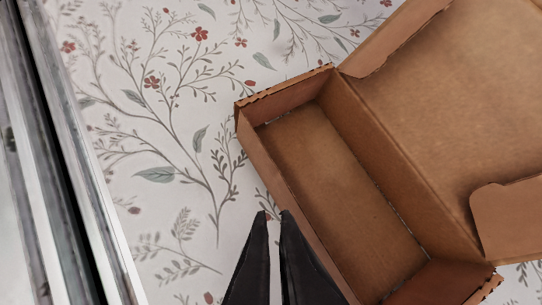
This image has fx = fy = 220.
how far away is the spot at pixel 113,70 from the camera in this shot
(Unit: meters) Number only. 0.206
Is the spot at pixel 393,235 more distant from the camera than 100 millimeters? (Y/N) Y
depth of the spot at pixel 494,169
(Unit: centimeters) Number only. 13.5
